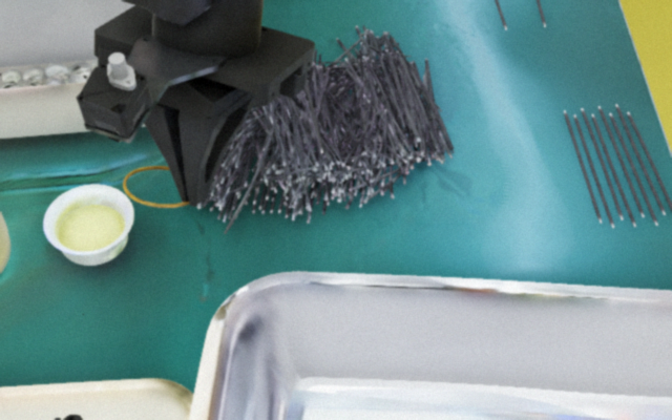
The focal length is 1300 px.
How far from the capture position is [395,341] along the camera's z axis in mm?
740

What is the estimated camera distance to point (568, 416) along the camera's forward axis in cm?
72.3

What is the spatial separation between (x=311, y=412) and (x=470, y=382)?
0.093 meters

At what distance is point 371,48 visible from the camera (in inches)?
35.77

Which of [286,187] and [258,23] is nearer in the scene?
[258,23]

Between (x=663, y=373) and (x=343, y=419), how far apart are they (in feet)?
0.596

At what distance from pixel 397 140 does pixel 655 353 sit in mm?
219

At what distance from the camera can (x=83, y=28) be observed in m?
0.835

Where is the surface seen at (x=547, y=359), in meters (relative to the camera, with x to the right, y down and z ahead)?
(0.120, 0.085, 0.735)

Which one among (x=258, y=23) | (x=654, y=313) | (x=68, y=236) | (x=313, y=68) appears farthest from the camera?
(x=313, y=68)

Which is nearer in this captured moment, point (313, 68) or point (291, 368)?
point (291, 368)

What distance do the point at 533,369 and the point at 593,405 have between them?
39 millimetres

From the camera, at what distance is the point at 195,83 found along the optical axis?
70.3 centimetres

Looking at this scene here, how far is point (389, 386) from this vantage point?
744mm

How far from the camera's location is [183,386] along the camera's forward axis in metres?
0.720

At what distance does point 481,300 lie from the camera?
73.0 cm

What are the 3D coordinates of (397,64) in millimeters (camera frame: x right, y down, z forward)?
(43, -101, 902)

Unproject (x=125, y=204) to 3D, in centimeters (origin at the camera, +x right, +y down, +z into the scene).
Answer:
(-13.1, -0.4, 80.5)

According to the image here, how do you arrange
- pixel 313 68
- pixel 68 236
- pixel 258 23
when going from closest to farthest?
pixel 258 23, pixel 68 236, pixel 313 68

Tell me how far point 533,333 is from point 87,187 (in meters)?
0.291

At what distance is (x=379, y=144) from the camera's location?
2.773 feet

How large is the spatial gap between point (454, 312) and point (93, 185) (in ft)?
0.800

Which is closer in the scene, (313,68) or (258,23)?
(258,23)
